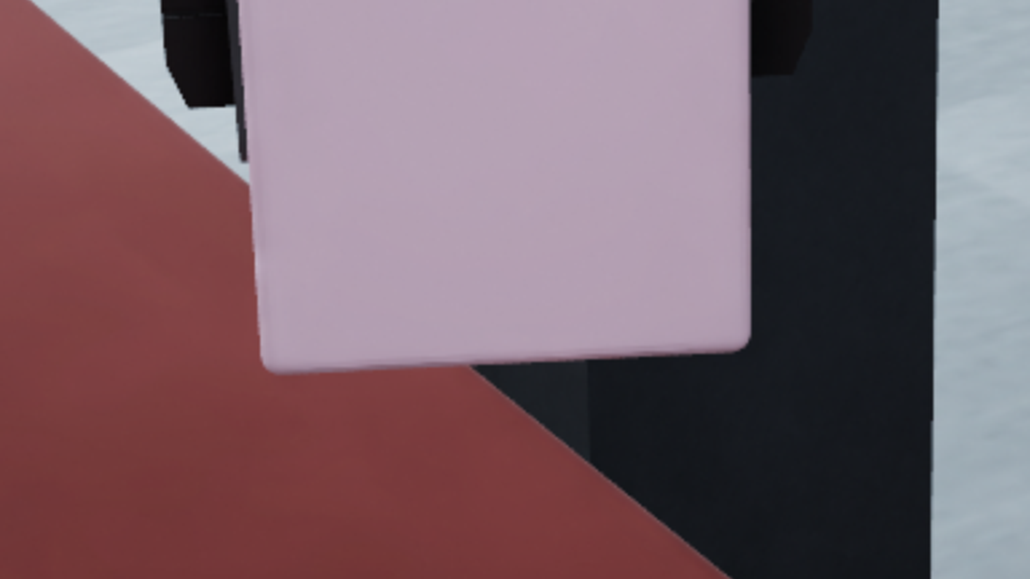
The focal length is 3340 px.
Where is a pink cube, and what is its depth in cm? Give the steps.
Position in the image: (551, 28)
Opposite edges: (244, 74), (747, 50)
Apparent size = √((747 - 244)² + (74 - 50)²) = 504 px
Real size ≈ 4.9 cm
Depth = focal length × real size / apparent size = 3340 × 4.9 / 504 = 32.5 cm
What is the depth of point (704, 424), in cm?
109.1
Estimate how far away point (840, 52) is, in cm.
107.4
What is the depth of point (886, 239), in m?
1.11
